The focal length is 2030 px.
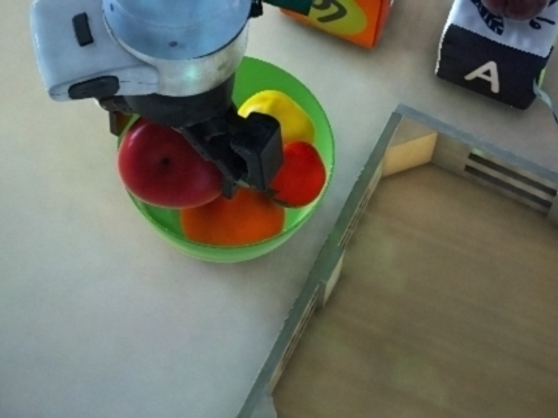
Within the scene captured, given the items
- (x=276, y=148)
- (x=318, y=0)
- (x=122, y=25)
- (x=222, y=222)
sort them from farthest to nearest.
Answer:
(x=318, y=0), (x=222, y=222), (x=276, y=148), (x=122, y=25)

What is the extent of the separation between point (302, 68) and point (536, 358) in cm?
29.0

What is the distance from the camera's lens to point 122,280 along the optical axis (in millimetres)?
1472

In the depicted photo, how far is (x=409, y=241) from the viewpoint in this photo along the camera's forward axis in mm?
1491

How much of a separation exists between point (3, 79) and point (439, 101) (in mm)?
333

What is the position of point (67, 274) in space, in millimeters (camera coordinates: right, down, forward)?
(-154, 48, 1472)

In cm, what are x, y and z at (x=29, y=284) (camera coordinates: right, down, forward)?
(-18.1, 5.4, 146.7)

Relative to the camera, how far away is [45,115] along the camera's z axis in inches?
60.07

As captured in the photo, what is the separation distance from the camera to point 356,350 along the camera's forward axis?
1.45 metres

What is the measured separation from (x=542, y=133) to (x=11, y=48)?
1.348 ft

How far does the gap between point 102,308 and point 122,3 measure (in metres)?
0.36

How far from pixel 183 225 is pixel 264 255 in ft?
0.24

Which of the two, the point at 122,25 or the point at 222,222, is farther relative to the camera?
the point at 222,222

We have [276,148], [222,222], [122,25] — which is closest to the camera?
[122,25]

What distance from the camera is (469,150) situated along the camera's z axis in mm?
1479

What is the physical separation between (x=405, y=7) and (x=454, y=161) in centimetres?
14.9

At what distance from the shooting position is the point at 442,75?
1.54 m

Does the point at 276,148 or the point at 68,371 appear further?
the point at 68,371

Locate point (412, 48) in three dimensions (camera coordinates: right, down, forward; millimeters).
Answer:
(103, -124, 1567)

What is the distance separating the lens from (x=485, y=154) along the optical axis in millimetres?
1474

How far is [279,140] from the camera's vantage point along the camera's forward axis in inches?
52.13

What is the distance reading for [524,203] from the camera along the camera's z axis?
1508 mm
